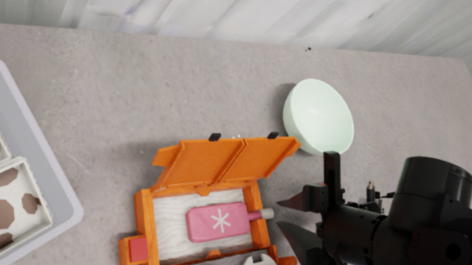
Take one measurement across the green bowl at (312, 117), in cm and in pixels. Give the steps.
Real size: about 12.8 cm
Edges: (292, 89), (345, 150)
Size in pixels = sqrt((345 - 292)^2 + (150 - 89)^2) = 81 px
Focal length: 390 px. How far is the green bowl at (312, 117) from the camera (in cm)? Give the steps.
Depth = focal length * real size / size in pixels = 390 * 12.8 / 81 = 61.6 cm
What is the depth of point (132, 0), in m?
0.534
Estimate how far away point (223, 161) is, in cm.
43.8
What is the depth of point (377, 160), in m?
0.716
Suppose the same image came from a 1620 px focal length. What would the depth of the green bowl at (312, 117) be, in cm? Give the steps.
Depth = focal length * real size / size in pixels = 1620 * 12.8 / 81 = 256.0 cm
